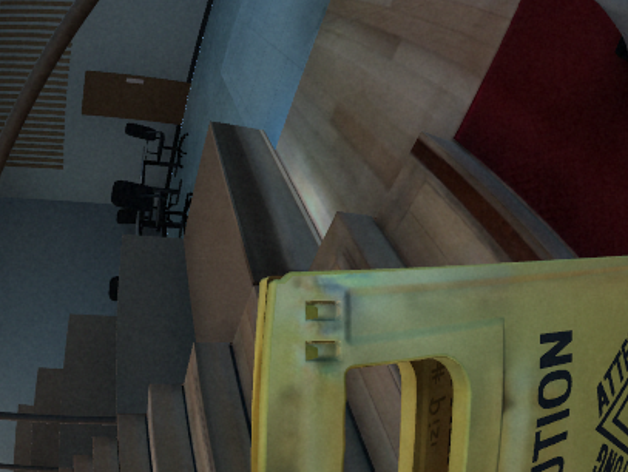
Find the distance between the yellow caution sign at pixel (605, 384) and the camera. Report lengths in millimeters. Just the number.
203
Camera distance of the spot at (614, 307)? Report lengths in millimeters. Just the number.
220
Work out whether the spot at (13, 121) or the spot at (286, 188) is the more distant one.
spot at (286, 188)
